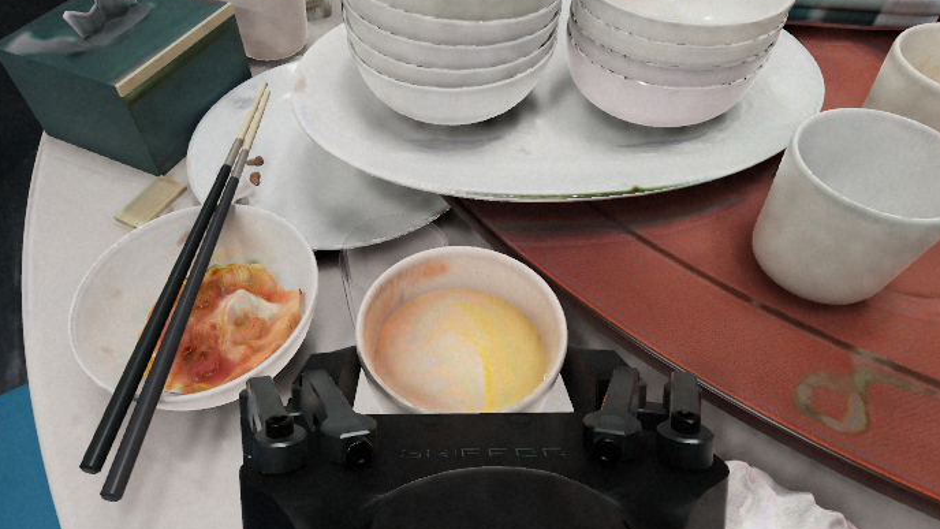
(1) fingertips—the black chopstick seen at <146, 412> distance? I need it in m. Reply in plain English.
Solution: Close to 0.135 metres.
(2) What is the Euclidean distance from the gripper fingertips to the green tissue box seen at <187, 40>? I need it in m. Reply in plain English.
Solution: Around 0.309 metres, I'd say.
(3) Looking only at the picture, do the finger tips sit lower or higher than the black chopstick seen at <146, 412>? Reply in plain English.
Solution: In the picture, the finger tips appear higher than the black chopstick seen at <146, 412>.
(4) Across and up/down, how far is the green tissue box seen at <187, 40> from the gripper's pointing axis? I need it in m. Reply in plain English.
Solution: The gripper should go 0.175 metres left and 0.154 metres up.
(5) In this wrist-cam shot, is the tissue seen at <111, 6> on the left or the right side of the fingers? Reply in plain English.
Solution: I'd say left.
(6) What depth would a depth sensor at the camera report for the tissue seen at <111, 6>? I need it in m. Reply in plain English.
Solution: Around 0.415 metres.
